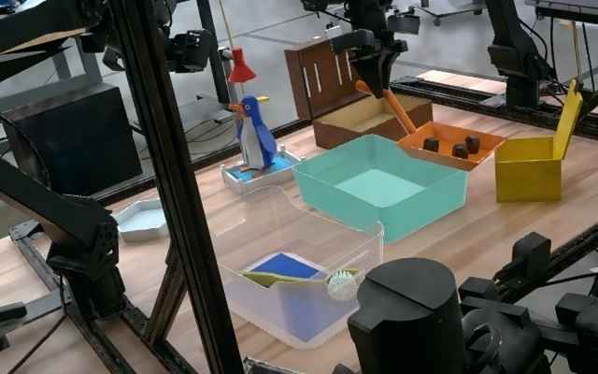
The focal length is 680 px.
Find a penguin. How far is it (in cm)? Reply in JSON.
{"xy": [258, 150], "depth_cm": 125.9}
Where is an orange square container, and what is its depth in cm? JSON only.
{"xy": [428, 130], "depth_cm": 111.4}
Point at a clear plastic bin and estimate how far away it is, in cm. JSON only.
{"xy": [301, 231], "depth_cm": 99.8}
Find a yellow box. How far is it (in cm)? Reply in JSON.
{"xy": [541, 163], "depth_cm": 103.2}
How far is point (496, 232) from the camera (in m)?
1.00
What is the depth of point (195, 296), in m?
0.61
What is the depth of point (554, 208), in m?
1.04
